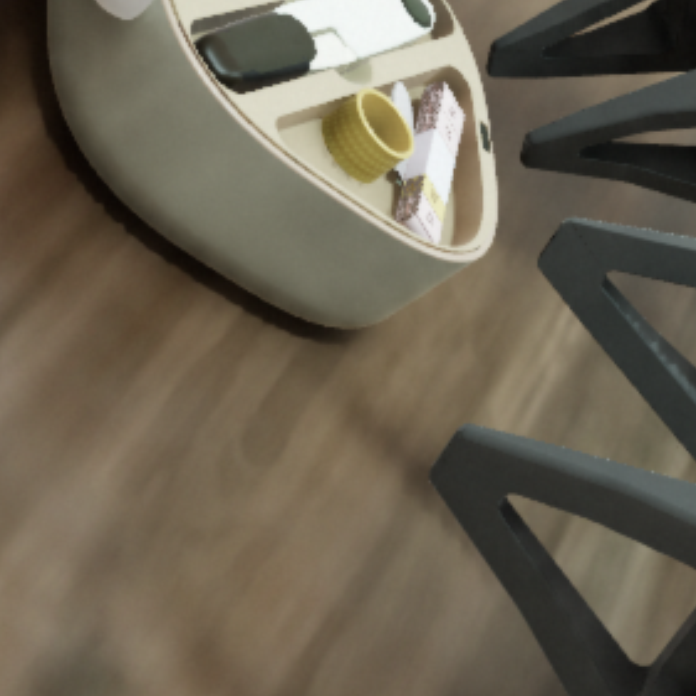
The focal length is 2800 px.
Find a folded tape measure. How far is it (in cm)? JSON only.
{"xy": [427, 182], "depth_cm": 68.5}
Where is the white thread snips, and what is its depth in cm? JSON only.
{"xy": [330, 26], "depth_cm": 68.3}
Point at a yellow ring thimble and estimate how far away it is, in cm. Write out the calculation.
Pixel: (365, 142)
Edge pixels: (344, 103), (391, 168)
Size in the image = √((391 − 344)² + (168 − 103)²) = 80 px
Real size ≈ 1.9 cm
Distance = focal length × real size / size in the image = 2800 × 1.9 / 80 = 66.5 cm
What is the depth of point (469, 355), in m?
0.747
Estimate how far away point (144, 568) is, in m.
0.586
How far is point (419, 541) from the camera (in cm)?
67.9
